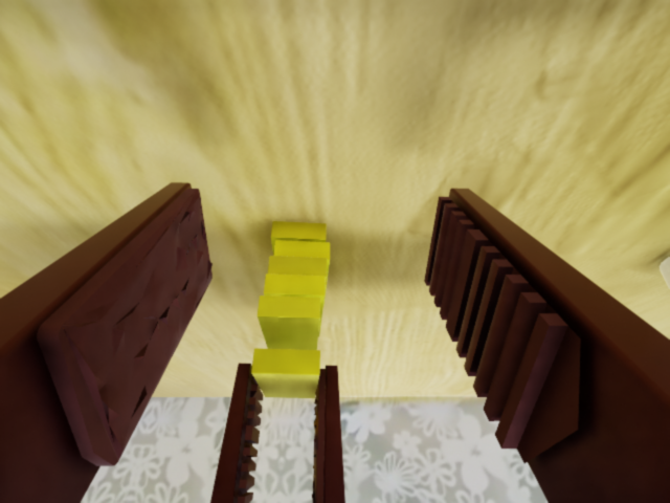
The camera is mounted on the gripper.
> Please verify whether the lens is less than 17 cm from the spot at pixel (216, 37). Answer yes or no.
Yes
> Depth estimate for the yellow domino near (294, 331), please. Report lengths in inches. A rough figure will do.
5 in
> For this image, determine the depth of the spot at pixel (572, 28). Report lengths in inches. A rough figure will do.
3 in
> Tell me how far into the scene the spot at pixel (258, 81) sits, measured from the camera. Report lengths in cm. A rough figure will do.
9 cm
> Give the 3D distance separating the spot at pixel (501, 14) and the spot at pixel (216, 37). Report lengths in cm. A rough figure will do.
6 cm
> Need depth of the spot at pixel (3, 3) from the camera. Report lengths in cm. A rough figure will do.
7 cm
